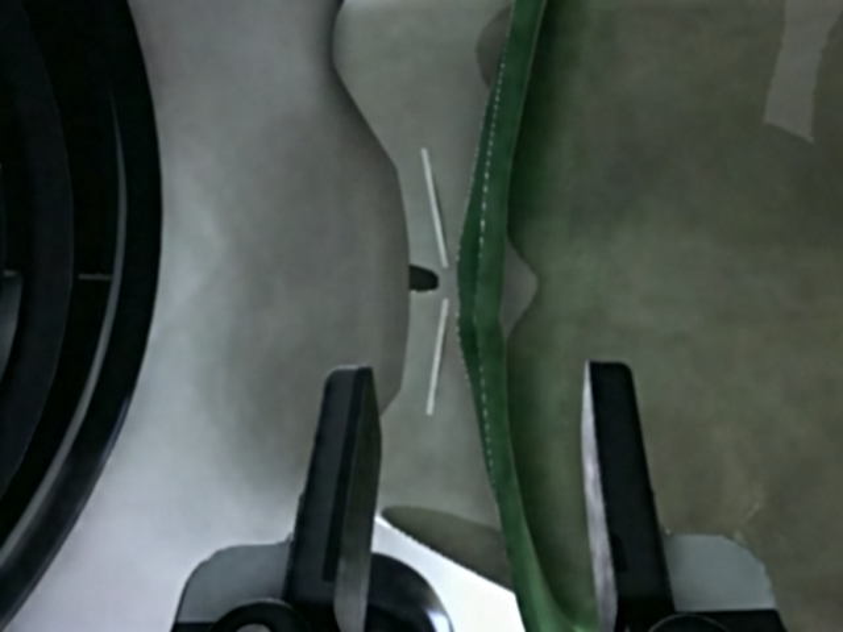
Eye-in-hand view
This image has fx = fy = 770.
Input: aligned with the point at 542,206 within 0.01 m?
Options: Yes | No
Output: No
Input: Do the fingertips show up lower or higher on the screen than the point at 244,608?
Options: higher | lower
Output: higher
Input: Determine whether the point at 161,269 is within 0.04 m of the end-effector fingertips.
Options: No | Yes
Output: No
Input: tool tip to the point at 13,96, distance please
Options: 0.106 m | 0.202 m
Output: 0.106 m
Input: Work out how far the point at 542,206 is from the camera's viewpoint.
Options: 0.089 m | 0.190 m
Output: 0.190 m
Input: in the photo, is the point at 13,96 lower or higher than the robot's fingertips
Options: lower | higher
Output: higher
